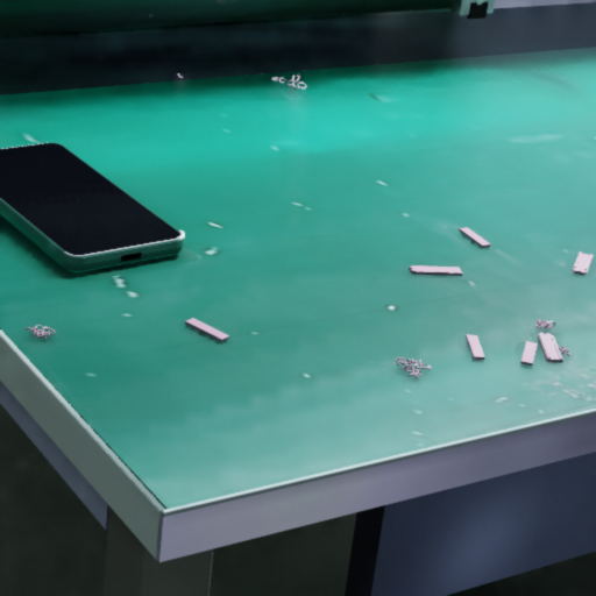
[request] What's the camera depth reading for point (98, 490)?
[reply] It's roughly 749 mm from the lens.
[request] Could you work out the distance between the black phone at (34, 177) and the pink plastic scraps at (459, 271)?
[reply] That's roughly 267 mm.
[request] From where the camera sits, does the black phone at (34, 177) lie nearer than point (567, 451)? Yes or no?
[reply] no
[request] Who's farther from the camera here, point (384, 441) or point (15, 199)?
[reply] I think point (15, 199).
[request] The pink plastic scraps at (459, 271) closer than 500 mm to the lens? Yes or no?
[reply] no
[request] Need depth of point (77, 250) from the camera.
[reply] About 904 mm from the camera.
[request] What is the distance between the camera and point (64, 240)?
[reply] I'd estimate 914 mm.
[request] the camera and point (466, 105) more than 2000 mm apart? Yes or no?
[reply] no
